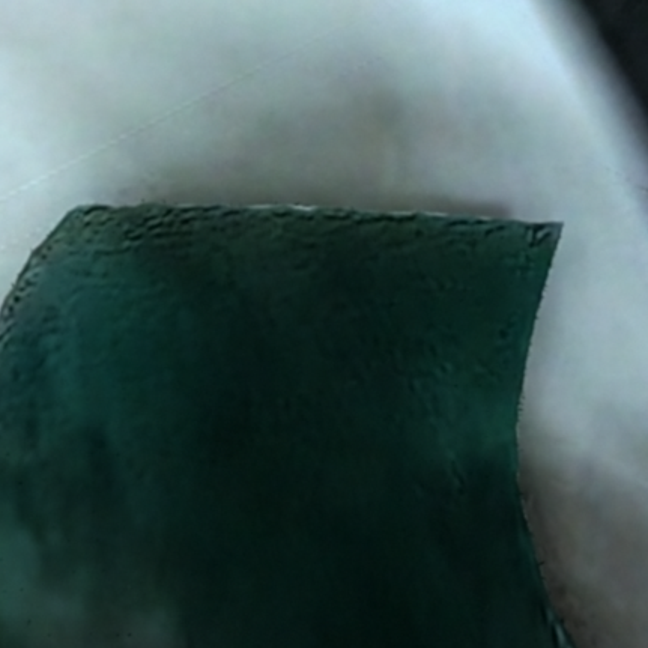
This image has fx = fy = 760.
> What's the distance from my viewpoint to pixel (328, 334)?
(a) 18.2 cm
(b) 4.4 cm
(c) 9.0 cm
c
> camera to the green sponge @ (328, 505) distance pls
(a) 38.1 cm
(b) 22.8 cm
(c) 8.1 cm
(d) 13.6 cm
c
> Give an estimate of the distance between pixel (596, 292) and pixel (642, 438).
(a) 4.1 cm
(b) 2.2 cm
b
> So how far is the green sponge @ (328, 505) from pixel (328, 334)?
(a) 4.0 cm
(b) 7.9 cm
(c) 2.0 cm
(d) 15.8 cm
c
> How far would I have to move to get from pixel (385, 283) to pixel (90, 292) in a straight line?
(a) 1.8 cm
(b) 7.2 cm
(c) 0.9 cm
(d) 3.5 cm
d
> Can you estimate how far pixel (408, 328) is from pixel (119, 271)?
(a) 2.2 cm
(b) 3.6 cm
b
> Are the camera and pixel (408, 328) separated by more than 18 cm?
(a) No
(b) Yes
a
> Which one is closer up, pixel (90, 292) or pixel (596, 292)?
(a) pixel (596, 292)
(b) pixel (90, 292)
b
